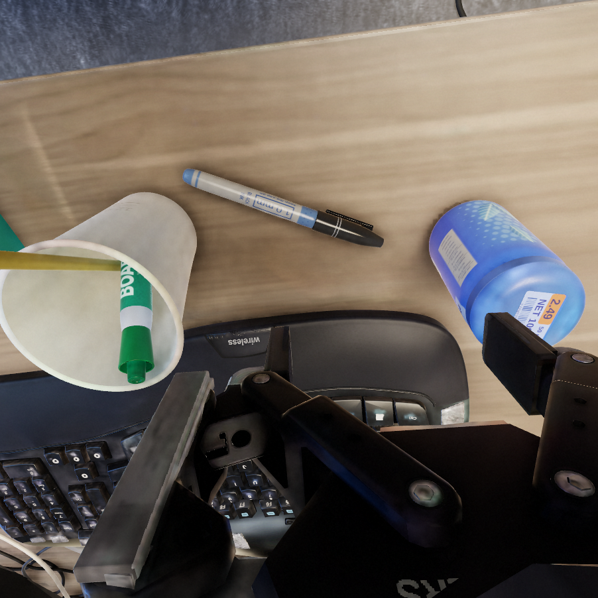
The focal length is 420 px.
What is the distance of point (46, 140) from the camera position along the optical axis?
259 millimetres

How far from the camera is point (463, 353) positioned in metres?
0.349

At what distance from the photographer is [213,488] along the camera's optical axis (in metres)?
0.109

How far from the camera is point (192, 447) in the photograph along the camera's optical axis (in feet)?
0.312

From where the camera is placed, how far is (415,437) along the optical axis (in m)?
0.095

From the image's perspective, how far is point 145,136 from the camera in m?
0.257

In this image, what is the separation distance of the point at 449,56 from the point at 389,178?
2.84 inches

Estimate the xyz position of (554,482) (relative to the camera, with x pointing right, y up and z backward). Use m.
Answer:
(0.044, -0.031, -0.070)

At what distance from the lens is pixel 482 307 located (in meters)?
0.207

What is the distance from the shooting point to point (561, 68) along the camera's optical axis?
0.236 meters

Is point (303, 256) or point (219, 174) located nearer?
point (219, 174)

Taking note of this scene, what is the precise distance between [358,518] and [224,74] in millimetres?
240

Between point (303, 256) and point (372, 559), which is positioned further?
point (303, 256)

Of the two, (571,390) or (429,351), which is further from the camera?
(429,351)

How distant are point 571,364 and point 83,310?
0.246 m

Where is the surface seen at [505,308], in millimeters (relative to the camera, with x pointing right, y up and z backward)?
(101, -5, -204)

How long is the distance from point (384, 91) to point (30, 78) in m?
0.204

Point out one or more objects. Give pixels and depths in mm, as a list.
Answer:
- blue container [469,235]: 240 mm
- white cable [61,587]: 531 mm
- yellow writing utensil [44,261]: 174 mm
